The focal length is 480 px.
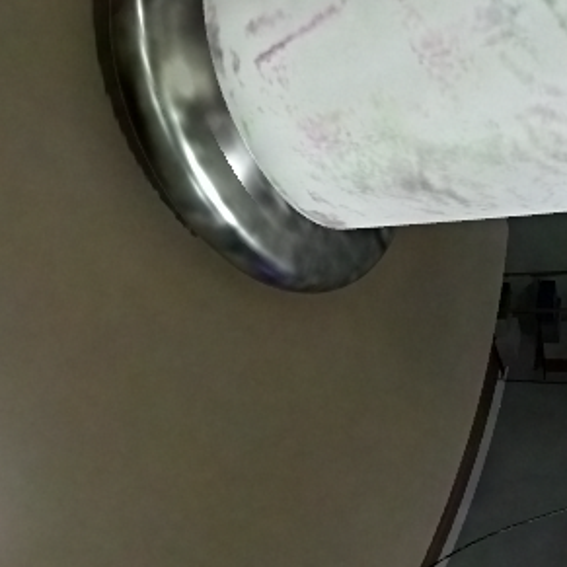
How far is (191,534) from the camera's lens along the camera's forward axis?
16.6 centimetres

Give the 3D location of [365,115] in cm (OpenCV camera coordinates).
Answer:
(2.2, -4.1, 11.6)

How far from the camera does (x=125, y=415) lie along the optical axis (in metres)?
0.141

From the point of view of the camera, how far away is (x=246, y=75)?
127 millimetres

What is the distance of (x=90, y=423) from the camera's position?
0.430 ft

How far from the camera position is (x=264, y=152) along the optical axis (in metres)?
0.142

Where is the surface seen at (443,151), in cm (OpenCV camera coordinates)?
(4.1, -3.1, 11.3)

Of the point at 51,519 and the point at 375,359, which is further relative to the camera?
the point at 375,359

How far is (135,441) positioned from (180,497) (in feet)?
0.110

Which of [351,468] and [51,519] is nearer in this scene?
[51,519]

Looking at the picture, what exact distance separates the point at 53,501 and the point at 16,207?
88mm

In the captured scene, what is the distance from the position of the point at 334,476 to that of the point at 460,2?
22.3 centimetres

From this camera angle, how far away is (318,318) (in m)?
0.221

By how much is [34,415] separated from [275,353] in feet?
0.339

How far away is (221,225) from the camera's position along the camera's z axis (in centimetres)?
13.9

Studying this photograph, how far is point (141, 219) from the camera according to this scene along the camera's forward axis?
14.3 cm
